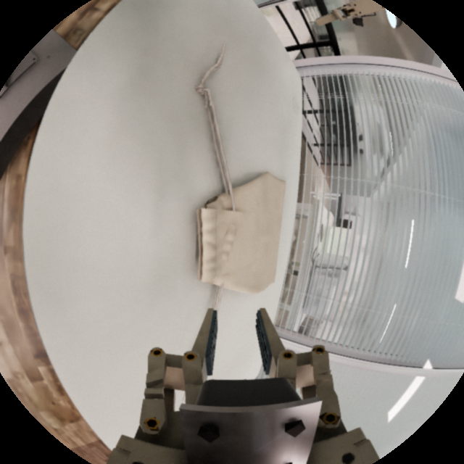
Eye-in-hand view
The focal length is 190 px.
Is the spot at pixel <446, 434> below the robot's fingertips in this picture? yes
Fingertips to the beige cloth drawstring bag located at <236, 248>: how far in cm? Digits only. 13.4
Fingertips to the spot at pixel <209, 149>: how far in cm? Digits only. 19.6
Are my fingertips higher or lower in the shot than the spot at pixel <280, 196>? lower
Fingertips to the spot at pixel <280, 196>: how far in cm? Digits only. 34.1
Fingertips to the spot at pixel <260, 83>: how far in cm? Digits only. 40.6
